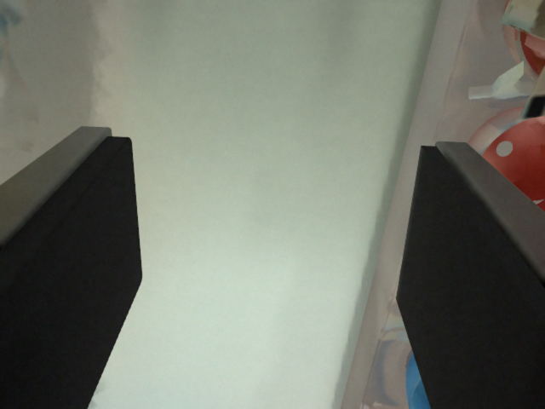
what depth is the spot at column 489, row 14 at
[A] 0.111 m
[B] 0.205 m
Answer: [A] 0.111 m
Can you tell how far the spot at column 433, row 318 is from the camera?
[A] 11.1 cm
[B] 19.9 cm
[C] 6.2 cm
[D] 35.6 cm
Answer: [C] 6.2 cm
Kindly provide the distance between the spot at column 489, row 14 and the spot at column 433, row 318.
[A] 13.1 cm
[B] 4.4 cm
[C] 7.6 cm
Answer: [C] 7.6 cm
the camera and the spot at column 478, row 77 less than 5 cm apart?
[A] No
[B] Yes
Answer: [A] No
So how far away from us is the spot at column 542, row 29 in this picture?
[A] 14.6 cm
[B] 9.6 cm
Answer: [B] 9.6 cm
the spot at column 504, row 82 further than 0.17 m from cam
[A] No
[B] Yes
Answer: [A] No
